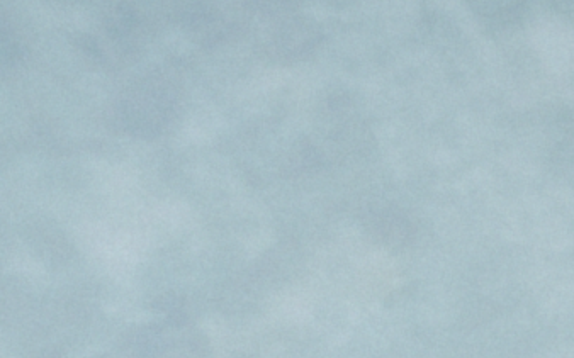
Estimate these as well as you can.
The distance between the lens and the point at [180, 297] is 25.6 centimetres.
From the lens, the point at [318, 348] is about 26.0 centimetres away.
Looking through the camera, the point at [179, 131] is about 24.4 centimetres away.
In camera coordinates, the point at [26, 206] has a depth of 24.9 centimetres.
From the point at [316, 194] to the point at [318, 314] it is 2.5 centimetres.
